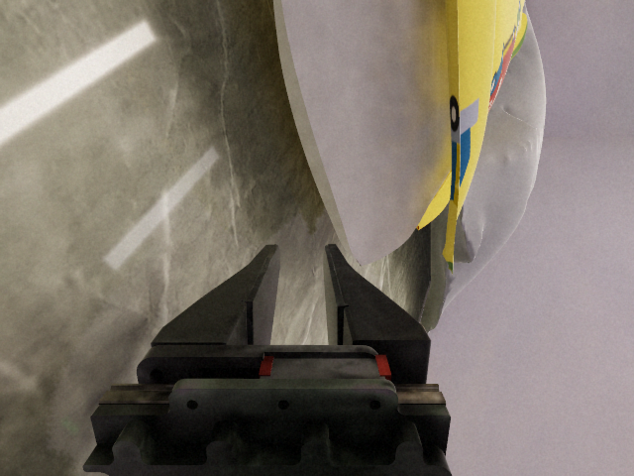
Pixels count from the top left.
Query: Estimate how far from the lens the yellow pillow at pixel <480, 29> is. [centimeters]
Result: 18.5 centimeters
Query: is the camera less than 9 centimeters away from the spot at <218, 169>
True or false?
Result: false
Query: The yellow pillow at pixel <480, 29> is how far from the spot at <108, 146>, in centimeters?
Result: 17.9 centimeters
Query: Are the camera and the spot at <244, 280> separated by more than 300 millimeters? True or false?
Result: false
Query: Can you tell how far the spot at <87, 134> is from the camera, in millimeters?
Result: 134 millimeters
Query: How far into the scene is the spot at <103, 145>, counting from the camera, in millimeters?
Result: 139 millimeters
